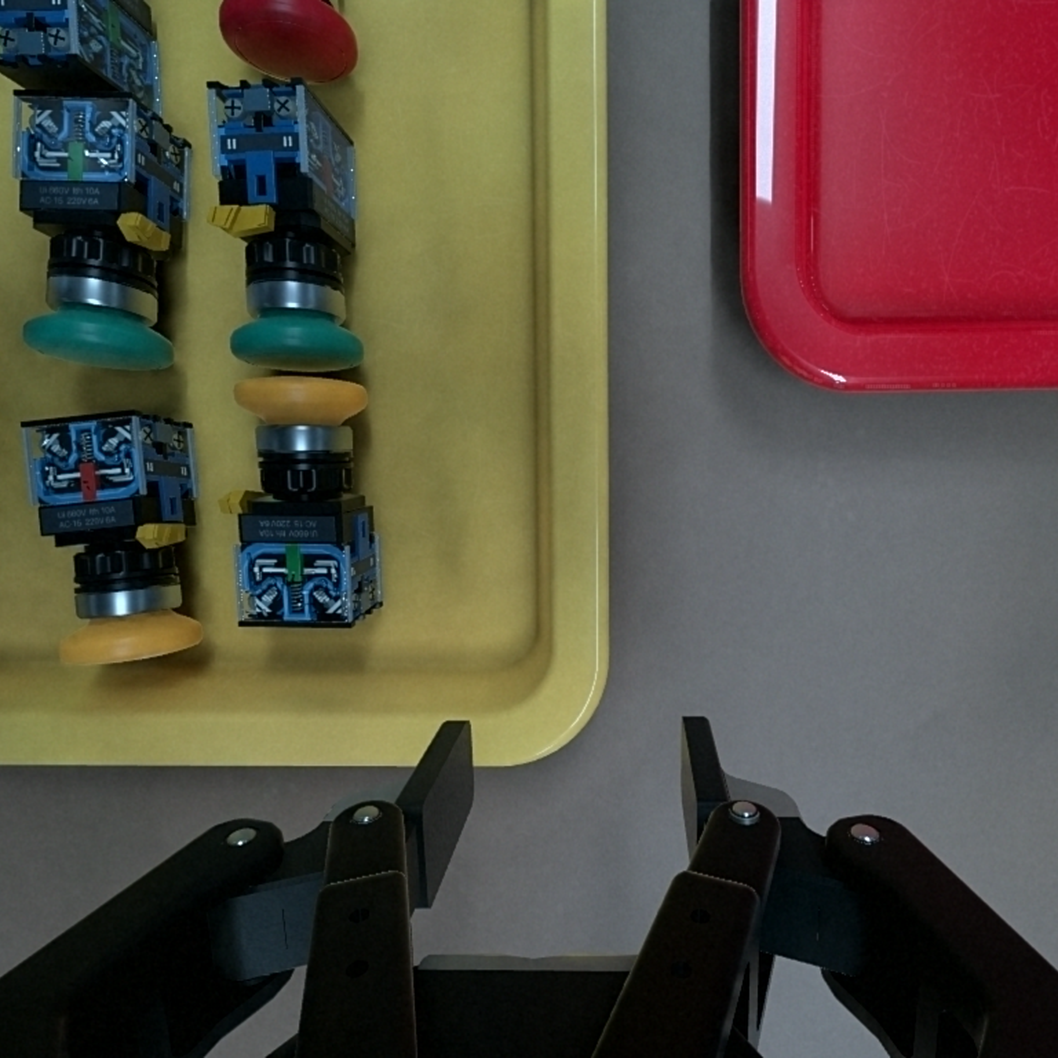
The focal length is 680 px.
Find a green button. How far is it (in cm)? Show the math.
Pixel: (123, 196)
Opposite edges: (101, 90), (101, 367)
Apparent size = 367 - 90 = 277 px
True size ≈ 8.2 cm
Distance = focal length × true size / apparent size = 680 × 8.2 / 277 = 20.1 cm
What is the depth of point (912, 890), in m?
0.095
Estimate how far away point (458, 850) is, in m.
0.251
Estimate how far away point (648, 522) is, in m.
0.242
